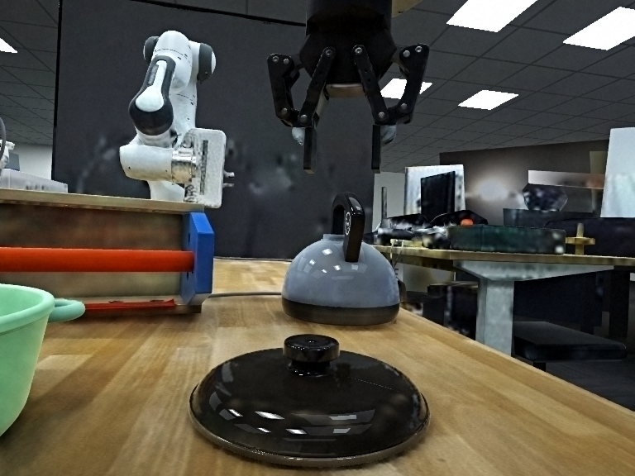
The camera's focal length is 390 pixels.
Which has more distance from the camera: the grey kettle at (341,296) or the spot at (227,208)? -> the spot at (227,208)
What depth would a depth sensor at the camera report for the black pot lid at (301,421)? -> ~15.5 cm
am i right that the spot at (238,333) is further from camera than the spot at (245,447) -> yes
Does the spot at (250,156) appear closer to the camera than the spot at (472,351) in this picture? -> no
Compute the depth of the spot at (307,373) in camera coordinates. -> ~19.7 cm
Guess how far the spot at (247,121) is from the lens. -> ~215.3 cm
Work out how far the black pot lid at (301,421) is from the spot at (307,373). -> ~4.2 cm
